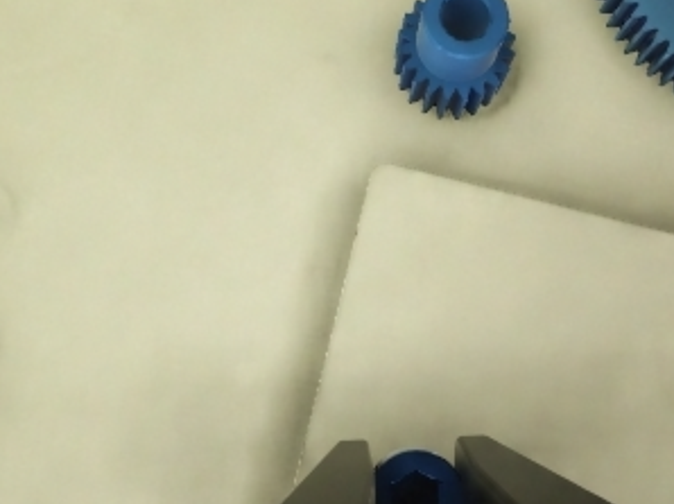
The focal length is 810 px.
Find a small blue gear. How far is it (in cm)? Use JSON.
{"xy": [444, 55], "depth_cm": 14.0}
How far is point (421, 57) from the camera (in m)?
0.148
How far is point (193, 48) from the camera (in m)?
0.158
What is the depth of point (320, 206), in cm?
15.7
